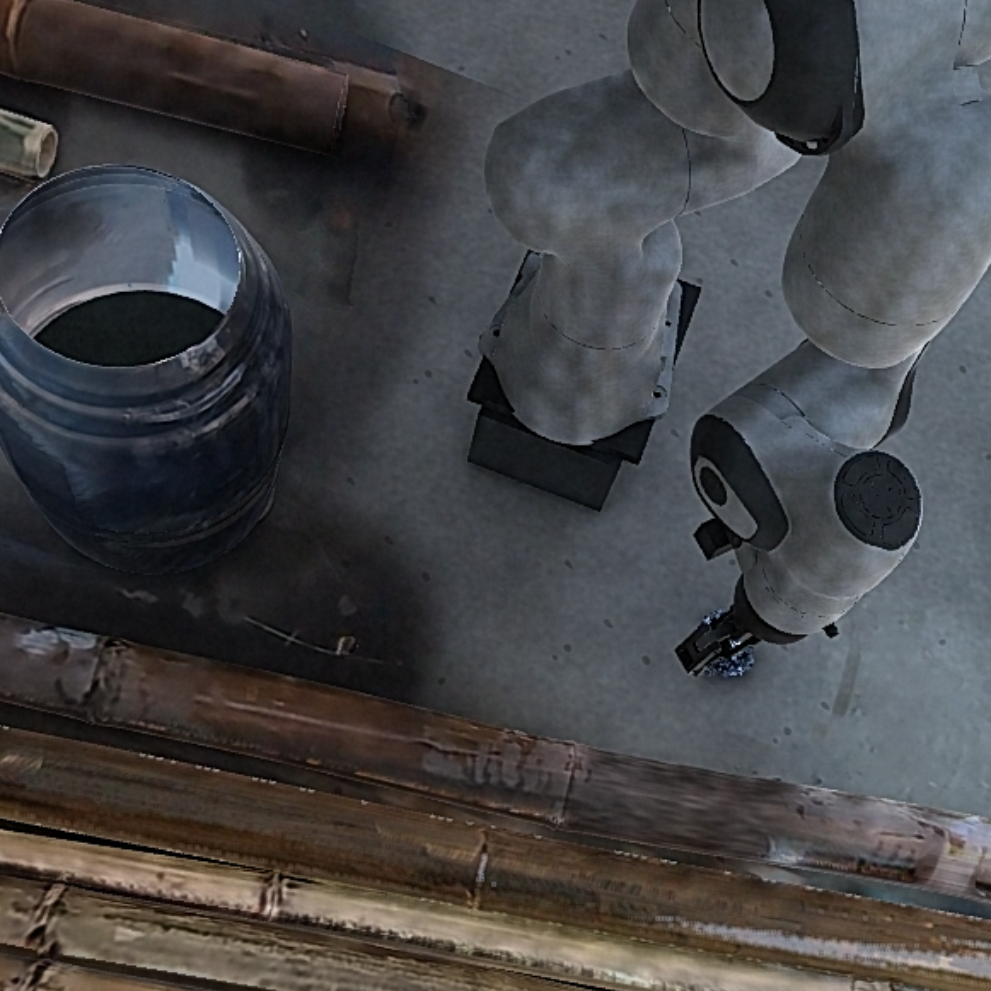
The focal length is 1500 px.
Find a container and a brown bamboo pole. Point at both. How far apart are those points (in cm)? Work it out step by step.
Container: at (156, 326), depth ≈ 130.3 cm
Brown bamboo pole: at (606, 899), depth ≈ 126.5 cm
Gap in the image plane ≈ 62.9 cm
Depth gap = 130.3 − 126.5 = 3.8 cm
Straight-line distance = √(gap in the image plane² + depth gap²) = √(62.9² + 3.8²) = 63.0 cm
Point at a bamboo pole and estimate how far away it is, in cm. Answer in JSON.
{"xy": [52, 911], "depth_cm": 120.0}
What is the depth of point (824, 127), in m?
0.770
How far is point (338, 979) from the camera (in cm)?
121.7
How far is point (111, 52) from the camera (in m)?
1.477
